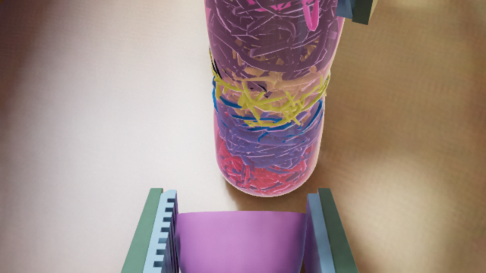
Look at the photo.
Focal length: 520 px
how far left right up down to get on the blue rubber bands at pixel 279,127
Answer in a sentence.
=> The in-plane displacement between the gripper axis and the blue rubber bands at pixel 279,127 amounts to 1.1 cm to the right and 2.7 cm up.
how far left right up down to get on the yellow rubber bands at pixel 247,101
Answer in a sentence.
=> The in-plane displacement between the gripper axis and the yellow rubber bands at pixel 247,101 amounts to 0.2 cm to the right and 3.7 cm up.
Determine the axial distance between the fingertips and the yellow rubber bands at pixel 247,101. Answer in a sentence.
=> The forward distance from the fingertips along the gripper's pointing direction to the yellow rubber bands at pixel 247,101 is 0.5 cm.
